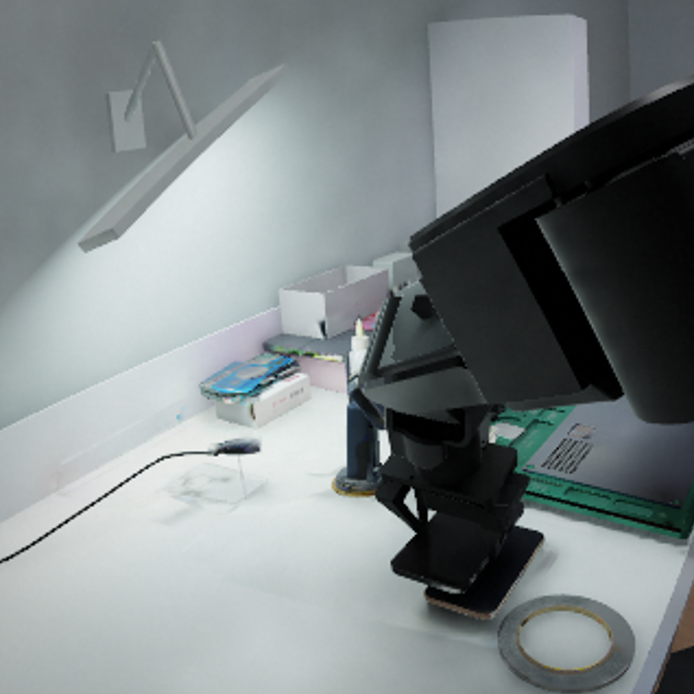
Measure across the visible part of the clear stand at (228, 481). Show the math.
Real span ≈ 11.7 cm
Endpoints: (168, 492), (262, 475)
Apparent span = √((262 − 168)² + (492 − 475)²) = 96 px
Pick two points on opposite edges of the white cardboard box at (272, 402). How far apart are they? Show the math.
Real span ≈ 13.7 cm
Endpoints: (222, 420), (309, 390)
Apparent span = √((309 − 222)² + (420 − 390)²) = 92 px
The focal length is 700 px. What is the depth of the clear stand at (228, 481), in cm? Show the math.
Depth = focal length × real span ÷ apparent span = 700 × 11.7 ÷ 96 = 85.3 cm
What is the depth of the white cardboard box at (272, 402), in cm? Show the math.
Depth = focal length × real span ÷ apparent span = 700 × 13.7 ÷ 92 = 104.2 cm
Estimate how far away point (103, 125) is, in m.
0.771
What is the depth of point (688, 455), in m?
0.774
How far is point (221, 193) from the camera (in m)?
0.970
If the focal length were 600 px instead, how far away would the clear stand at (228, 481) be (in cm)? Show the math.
Depth = focal length × real span ÷ apparent span = 600 × 11.7 ÷ 96 = 73.1 cm
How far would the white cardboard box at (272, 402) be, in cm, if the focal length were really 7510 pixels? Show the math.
Depth = focal length × real span ÷ apparent span = 7510 × 13.7 ÷ 92 = 1118.3 cm
